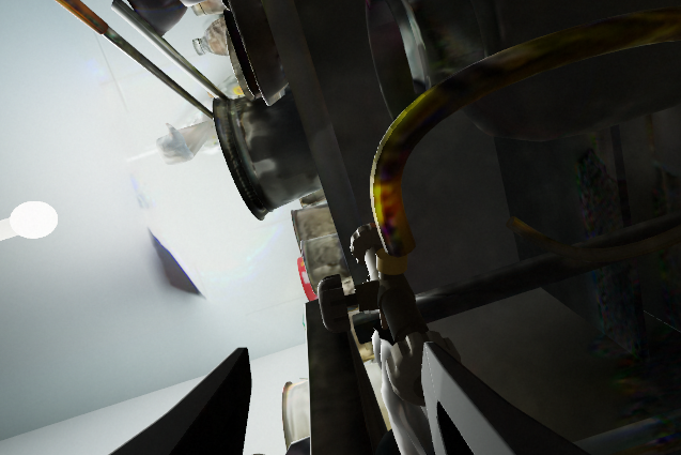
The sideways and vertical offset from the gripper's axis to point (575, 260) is 291mm right and 143mm down.
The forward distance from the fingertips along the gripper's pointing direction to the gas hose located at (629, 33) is 99mm.
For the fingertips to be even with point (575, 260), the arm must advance 300mm.
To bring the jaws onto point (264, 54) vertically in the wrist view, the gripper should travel 88mm up.
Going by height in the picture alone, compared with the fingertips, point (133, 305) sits higher.
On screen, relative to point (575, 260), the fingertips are lower.
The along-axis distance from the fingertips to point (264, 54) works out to 392mm.
